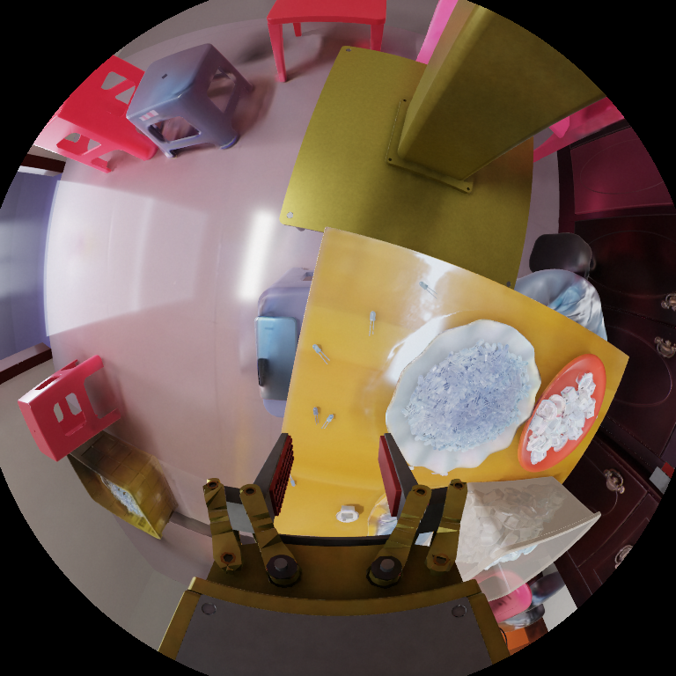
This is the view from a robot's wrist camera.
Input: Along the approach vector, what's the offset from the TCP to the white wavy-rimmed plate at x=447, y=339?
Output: 6.9 centimeters.
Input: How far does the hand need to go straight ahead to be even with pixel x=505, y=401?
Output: 6.4 centimeters.
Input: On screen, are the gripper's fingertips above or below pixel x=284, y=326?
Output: Below.
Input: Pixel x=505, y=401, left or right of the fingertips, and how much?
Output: 18.8 centimeters right.
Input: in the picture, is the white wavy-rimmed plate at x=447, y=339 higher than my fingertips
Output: Yes.
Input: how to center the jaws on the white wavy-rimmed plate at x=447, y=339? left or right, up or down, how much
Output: 10.5 centimeters right, 6.4 centimeters up.
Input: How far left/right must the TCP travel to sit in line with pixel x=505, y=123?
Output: 19.9 centimeters right.
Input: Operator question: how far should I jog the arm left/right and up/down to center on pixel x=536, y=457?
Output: 30.4 centimeters right, 12.1 centimeters down.
